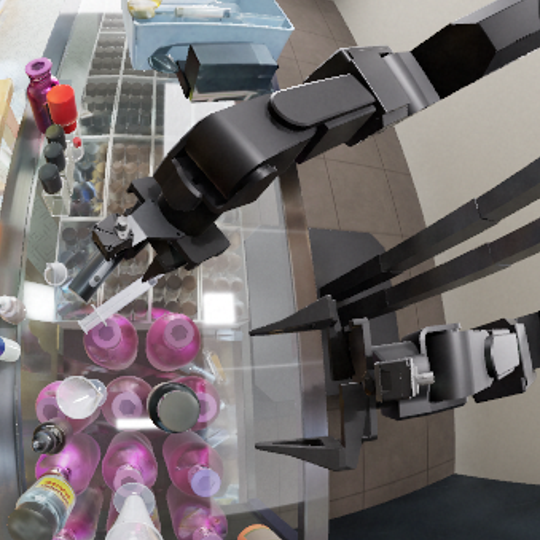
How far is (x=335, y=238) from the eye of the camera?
4.439ft

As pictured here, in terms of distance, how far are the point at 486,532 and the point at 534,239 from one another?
102.8cm

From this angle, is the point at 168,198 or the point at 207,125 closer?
the point at 207,125

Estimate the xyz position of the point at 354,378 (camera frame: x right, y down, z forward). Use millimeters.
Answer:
(83, 101, 325)

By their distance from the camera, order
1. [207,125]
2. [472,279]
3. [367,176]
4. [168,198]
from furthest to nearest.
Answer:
[367,176] → [472,279] → [168,198] → [207,125]

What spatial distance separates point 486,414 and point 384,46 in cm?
168.0

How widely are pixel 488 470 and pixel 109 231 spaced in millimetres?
1914

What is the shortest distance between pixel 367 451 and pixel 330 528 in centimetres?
37.1

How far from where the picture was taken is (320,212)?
65.75 inches

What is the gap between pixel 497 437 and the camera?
134.2 centimetres

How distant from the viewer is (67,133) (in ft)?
1.188

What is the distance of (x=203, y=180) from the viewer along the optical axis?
0.295m

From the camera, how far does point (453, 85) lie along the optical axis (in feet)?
1.399

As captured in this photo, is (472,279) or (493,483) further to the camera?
(493,483)

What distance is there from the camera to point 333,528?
45.44 inches

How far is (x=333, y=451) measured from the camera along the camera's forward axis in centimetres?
25.7

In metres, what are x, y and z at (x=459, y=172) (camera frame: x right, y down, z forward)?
(1.012, -0.501, 1.666)

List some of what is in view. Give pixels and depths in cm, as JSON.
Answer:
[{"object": "tall plastic measuring cylinder", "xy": [72, 403], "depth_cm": 26.9}, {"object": "syringe", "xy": [136, 289], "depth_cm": 38.5}]
